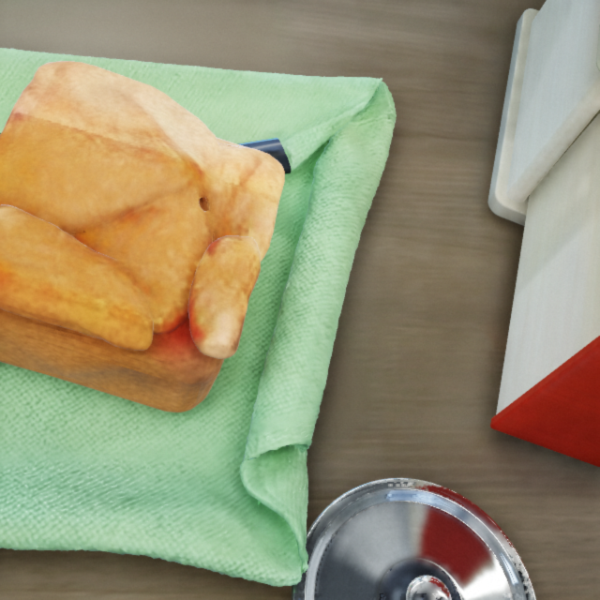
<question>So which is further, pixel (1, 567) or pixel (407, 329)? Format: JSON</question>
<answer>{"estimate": "pixel (407, 329)"}</answer>
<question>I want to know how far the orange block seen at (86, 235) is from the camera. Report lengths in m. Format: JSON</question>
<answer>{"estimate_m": 0.323}</answer>
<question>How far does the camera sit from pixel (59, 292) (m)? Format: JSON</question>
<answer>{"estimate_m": 0.303}</answer>
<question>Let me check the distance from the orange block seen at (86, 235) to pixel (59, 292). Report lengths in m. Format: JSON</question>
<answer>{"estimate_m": 0.028}</answer>
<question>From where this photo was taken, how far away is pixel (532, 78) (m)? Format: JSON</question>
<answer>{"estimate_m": 0.486}</answer>
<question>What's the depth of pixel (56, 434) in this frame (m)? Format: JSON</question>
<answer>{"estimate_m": 0.343}</answer>
